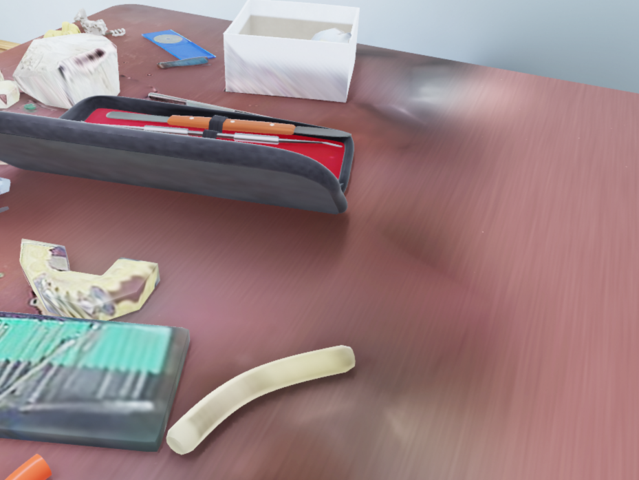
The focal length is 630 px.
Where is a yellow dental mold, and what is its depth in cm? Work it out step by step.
Pixel: (103, 293)
Edge pixels: (23, 273), (147, 296)
Size in pixels = √((147 − 23)² + (296 − 273)²) = 126 px
Real size ≈ 6.1 cm
Depth = focal length × real size ÷ size in pixels = 630 × 6.1 ÷ 126 = 30.5 cm
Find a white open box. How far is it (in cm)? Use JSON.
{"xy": [283, 34], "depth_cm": 55.9}
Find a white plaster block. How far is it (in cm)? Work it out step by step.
Pixel: (64, 66)
Edge pixels: (13, 78), (118, 65)
Size in pixels = √((118 − 13)² + (78 − 65)²) = 106 px
Real size ≈ 7.5 cm
Depth = focal length × real size ÷ size in pixels = 630 × 7.5 ÷ 106 = 44.6 cm
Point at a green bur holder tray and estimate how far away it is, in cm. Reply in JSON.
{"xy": [96, 368], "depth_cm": 26.0}
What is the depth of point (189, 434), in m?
0.232
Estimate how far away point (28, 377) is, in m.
0.255
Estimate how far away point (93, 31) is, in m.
0.578
